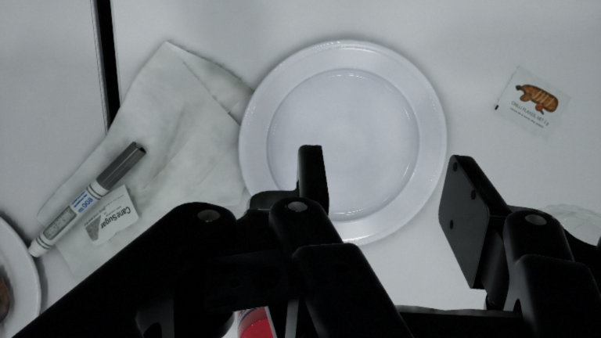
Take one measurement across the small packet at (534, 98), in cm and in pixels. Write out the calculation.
Real size ≈ 4.6 cm
Edges: (520, 124), (545, 81)
Size in the image = √((545 − 520)² + (124 − 81)²) = 50 px
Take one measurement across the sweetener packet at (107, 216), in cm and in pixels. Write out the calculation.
Real size ≈ 4.9 cm
Edges: (86, 231), (131, 201)
Size in the image = √((131 − 86)² + (231 − 201)²) = 54 px
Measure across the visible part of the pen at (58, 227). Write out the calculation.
Real size ≈ 8.7 cm
Edges: (31, 255), (100, 186)
Size in the image = √((100 − 31)² + (255 − 186)²) = 98 px
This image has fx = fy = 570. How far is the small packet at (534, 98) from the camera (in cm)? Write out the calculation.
Depth = focal length × real size / size in the image = 570 × 4.6 / 50 = 52.4 cm
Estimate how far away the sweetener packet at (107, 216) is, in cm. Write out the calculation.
Depth = focal length × real size / size in the image = 570 × 4.9 / 54 = 51.7 cm
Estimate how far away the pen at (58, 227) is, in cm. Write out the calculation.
Depth = focal length × real size / size in the image = 570 × 8.7 / 98 = 50.6 cm
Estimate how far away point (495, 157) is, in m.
0.546
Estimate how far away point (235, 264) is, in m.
0.116
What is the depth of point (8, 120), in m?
0.487
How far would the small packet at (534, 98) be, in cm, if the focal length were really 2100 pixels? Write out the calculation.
Depth = focal length × real size / size in the image = 2100 × 4.6 / 50 = 193.2 cm
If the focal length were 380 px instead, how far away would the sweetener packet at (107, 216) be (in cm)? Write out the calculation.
Depth = focal length × real size / size in the image = 380 × 4.9 / 54 = 34.5 cm
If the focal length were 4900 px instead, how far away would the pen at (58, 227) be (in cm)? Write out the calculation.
Depth = focal length × real size / size in the image = 4900 × 8.7 / 98 = 435.0 cm
